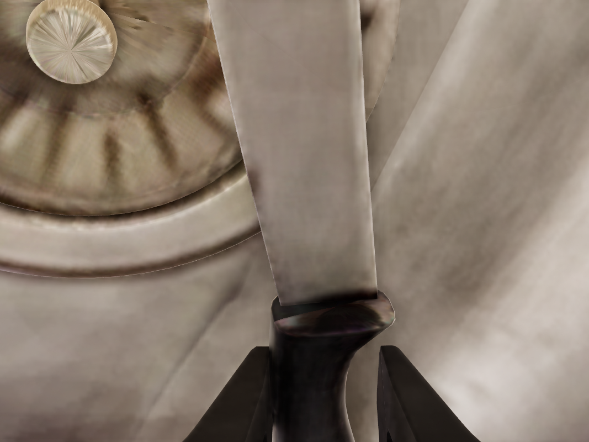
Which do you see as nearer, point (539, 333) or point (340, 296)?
point (340, 296)

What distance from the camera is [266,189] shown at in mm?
84

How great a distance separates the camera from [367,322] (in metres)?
0.099

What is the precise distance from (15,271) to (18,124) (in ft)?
0.087

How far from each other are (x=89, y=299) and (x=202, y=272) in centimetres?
2.2

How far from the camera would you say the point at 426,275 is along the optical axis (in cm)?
13.0

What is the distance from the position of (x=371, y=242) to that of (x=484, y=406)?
0.066 metres

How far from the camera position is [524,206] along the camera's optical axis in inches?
4.58

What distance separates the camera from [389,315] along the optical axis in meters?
0.101

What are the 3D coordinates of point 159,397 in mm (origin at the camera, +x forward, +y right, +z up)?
(145, -31, -41)

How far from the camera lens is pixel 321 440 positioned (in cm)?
11.7

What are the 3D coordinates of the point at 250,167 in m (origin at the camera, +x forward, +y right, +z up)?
(0.081, -0.006, 0.007)

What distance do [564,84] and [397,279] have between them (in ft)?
0.165

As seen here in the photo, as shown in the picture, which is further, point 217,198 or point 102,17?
point 217,198

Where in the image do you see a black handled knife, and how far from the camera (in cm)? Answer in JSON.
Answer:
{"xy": [283, 69], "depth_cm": 7.3}

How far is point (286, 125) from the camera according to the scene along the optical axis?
0.256 feet

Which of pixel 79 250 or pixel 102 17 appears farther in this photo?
pixel 79 250

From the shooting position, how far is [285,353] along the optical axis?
99 mm
